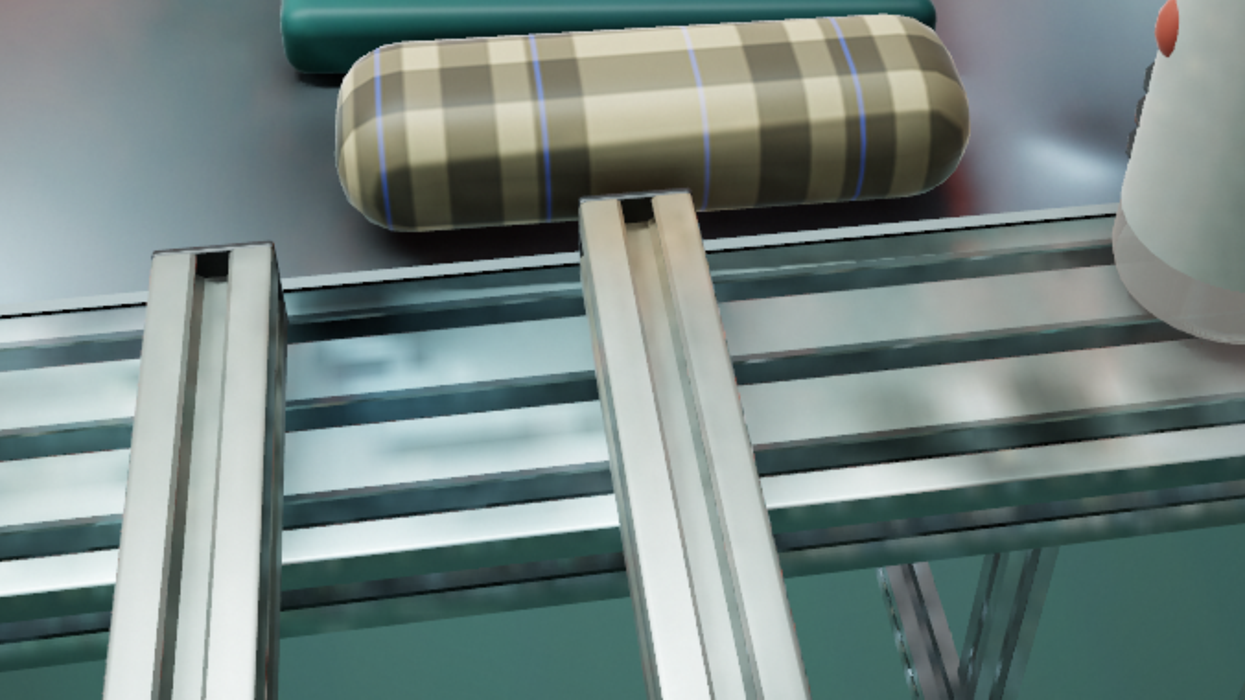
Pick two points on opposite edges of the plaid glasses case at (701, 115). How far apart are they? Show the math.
Real size ≈ 16.9 cm
Opposite edges: (335, 142), (966, 97)
Apparent size = √((966 − 335)² + (142 − 97)²) = 633 px
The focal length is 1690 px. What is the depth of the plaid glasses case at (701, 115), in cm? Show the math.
Depth = focal length × real size ÷ apparent size = 1690 × 16.9 ÷ 633 = 45.1 cm
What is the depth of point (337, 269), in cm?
45.5
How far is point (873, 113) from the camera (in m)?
0.453
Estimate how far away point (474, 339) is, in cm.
44.3
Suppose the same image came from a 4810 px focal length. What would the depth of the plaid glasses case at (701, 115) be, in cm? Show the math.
Depth = focal length × real size ÷ apparent size = 4810 × 16.9 ÷ 633 = 128.4 cm
